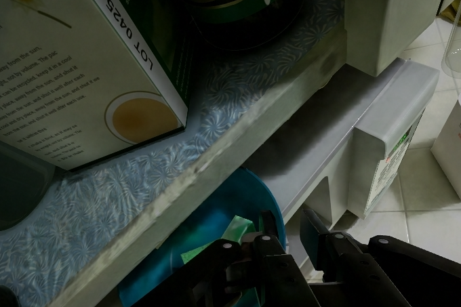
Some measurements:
The left/right gap between the gripper fingers and the surface at x=458, y=225 measures 297mm right.
The lateral shift required before the jaws line up with the surface at x=330, y=112 is 51mm right.
The fingertips would draw even with the surface at x=458, y=225 after a forward move of 193mm.
